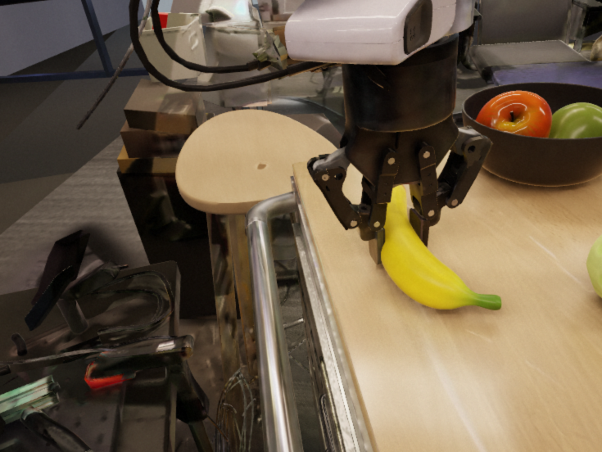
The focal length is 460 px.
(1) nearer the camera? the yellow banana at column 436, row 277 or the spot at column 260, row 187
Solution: yellow banana at column 436, row 277
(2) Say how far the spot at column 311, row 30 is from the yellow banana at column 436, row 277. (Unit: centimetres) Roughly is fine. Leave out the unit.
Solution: 19
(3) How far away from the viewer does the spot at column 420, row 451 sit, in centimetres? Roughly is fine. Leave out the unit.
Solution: 25
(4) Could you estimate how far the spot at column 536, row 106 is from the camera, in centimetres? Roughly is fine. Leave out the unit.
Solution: 45
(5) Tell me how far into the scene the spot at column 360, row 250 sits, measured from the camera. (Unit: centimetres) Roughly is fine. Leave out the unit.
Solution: 41
